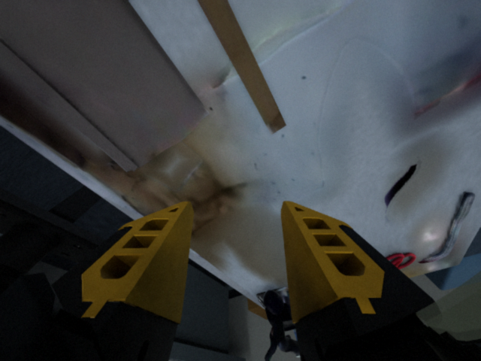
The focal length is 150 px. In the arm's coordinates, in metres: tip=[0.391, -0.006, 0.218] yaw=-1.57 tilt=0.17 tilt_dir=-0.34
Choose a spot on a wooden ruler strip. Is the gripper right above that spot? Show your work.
Wooden ruler strip: at (252, 77)
Spot straight below the gripper: (233, 142)
Gap right in the picture ≈ 0.024 m
Gap up in the picture ≈ 0.077 m
Picture right, in the arm's axes = (cos(yaw), sin(yaw)) = (cos(-1.57), sin(-1.57)) = (0.001, -1.000)
Picture up, in the arm's axes = (-sin(yaw), cos(yaw)) = (1.000, 0.001)
Move = gap right × picture right + gap up × picture up = 0.024 × (0.001, -1.000) + 0.077 × (1.000, 0.001) = (0.077, -0.024) m
Target = tip + move = (0.391, -0.006) + (0.077, -0.024) = (0.468, -0.030) m
Distance to move = √(0.077² + (-0.024)²) = 0.081 m
Lined up (within 0.02 m)? 0.081 ≥ 0.02, so no
